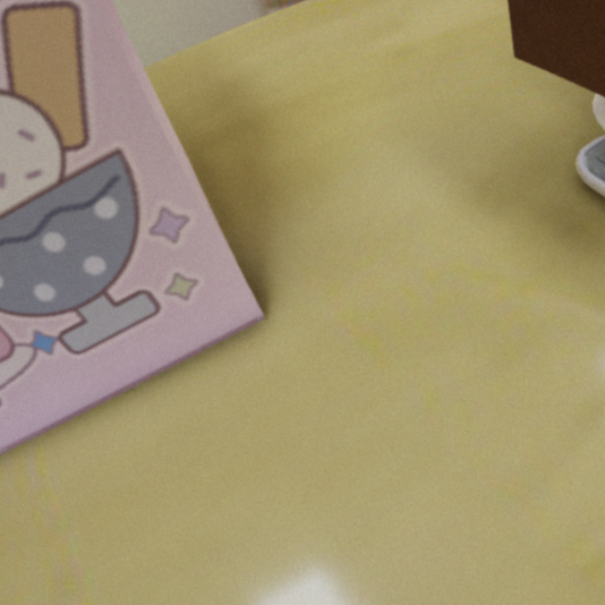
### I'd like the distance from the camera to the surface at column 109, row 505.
0.112 m

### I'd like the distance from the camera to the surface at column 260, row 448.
0.112 m

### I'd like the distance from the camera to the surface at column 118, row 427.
0.123 m

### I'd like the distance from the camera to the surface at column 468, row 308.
0.119 m

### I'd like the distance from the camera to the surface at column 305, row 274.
0.137 m

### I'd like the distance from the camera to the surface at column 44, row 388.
0.118 m

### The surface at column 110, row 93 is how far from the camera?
0.081 m

